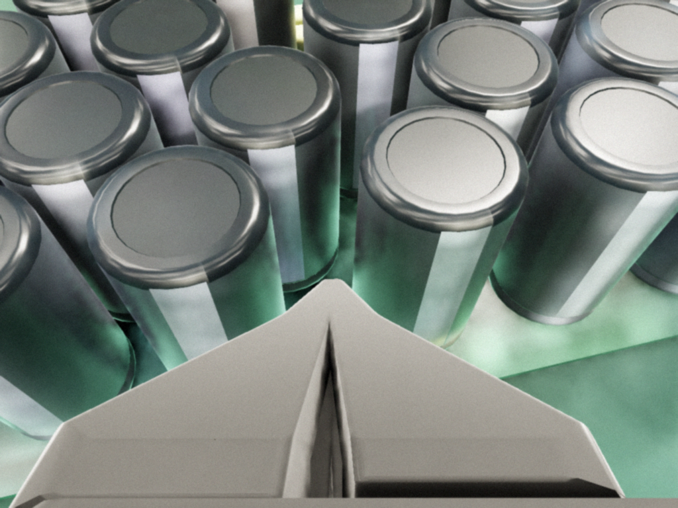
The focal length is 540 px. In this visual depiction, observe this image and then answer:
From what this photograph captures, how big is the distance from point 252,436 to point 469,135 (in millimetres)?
92

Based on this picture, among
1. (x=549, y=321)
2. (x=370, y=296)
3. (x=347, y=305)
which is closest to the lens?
(x=347, y=305)

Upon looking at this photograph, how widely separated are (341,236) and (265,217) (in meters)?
0.077

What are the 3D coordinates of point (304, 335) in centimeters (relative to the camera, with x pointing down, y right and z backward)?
(1.0, -0.4, -6.8)

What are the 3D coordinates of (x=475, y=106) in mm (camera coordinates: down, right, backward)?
(-34, 31, -124)

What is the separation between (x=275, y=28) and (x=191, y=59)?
0.042m

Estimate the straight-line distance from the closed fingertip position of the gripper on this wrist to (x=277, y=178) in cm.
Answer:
3.2

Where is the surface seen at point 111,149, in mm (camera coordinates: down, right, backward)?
(-22, -47, -113)

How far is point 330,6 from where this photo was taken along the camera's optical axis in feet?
0.470

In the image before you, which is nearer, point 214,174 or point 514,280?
point 214,174

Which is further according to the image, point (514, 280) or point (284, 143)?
point (514, 280)

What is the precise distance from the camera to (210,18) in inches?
5.47

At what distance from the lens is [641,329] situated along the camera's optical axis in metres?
0.162

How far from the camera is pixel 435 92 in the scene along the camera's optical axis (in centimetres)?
12.8

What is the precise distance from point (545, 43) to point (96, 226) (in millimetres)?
113

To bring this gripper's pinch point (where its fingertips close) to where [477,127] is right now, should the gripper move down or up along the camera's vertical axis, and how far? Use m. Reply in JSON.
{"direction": "up", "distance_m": 0.039}

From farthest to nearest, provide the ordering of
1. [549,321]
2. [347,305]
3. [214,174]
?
1. [549,321]
2. [214,174]
3. [347,305]

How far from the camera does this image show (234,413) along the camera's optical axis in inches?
1.75

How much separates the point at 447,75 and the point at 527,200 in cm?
3.7

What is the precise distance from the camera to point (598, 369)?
0.158m

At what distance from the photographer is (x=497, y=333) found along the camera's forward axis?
16.1cm

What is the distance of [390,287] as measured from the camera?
0.127 meters

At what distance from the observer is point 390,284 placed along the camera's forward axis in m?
0.126

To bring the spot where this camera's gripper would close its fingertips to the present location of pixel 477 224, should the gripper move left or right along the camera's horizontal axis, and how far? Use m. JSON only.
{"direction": "right", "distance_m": 0.028}

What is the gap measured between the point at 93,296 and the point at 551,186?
111mm

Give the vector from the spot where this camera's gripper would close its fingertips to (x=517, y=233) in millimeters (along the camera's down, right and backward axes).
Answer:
(-17, 49, -28)
